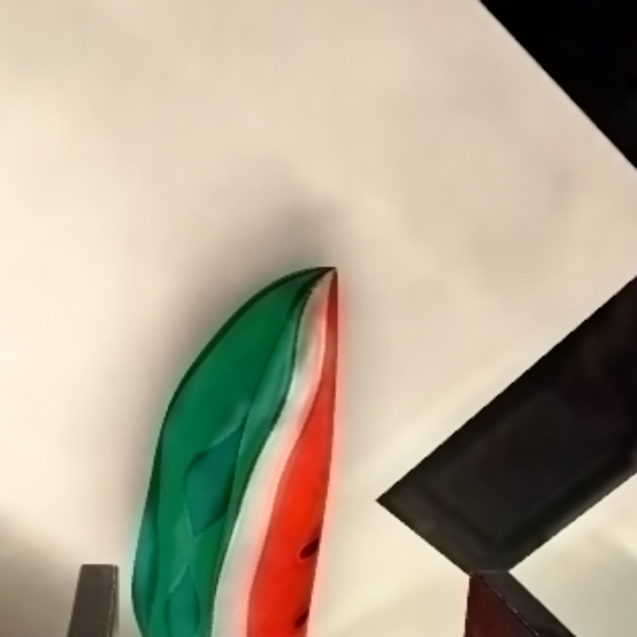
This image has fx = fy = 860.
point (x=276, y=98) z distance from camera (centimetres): 20.3
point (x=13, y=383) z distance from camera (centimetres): 21.6
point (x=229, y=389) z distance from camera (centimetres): 19.0
